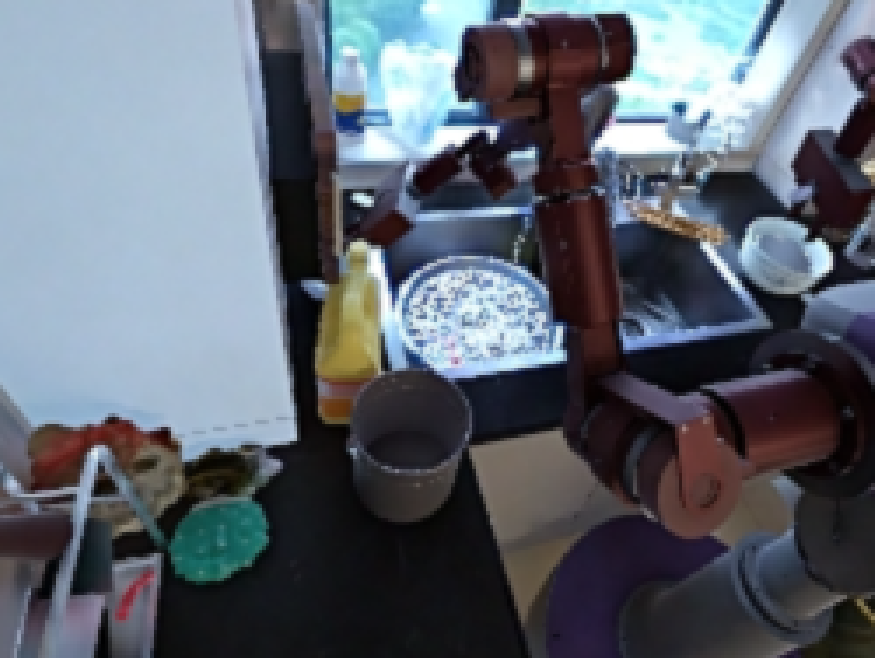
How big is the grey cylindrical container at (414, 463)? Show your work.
Real size ≈ 20.1 cm
Edges: (379, 517), (427, 371)
Apparent size = √((427 − 379)² + (517 − 371)²) = 154 px
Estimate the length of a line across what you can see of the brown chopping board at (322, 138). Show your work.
Real size ≈ 42.1 cm
Edges: (308, 4), (337, 282)
Apparent size = √((337 − 308)² + (282 − 4)²) = 280 px
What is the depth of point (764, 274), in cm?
118.8
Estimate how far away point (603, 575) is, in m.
1.260
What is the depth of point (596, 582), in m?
1.247
